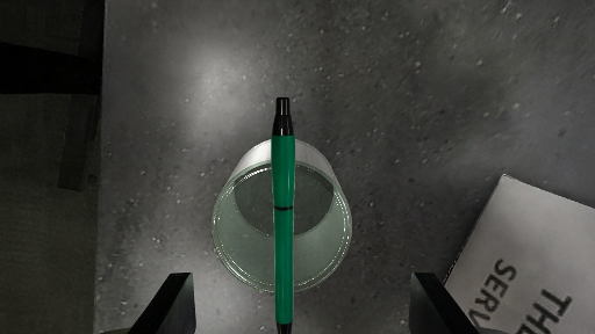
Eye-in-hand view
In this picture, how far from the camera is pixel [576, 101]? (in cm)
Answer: 27.5 centimeters
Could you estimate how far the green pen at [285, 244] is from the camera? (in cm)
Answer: 18.4 centimeters
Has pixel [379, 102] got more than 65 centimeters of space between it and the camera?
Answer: no
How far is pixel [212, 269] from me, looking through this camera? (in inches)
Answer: 11.6 inches
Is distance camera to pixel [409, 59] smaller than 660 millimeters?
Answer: yes
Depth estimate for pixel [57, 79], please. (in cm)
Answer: 72.8 centimeters
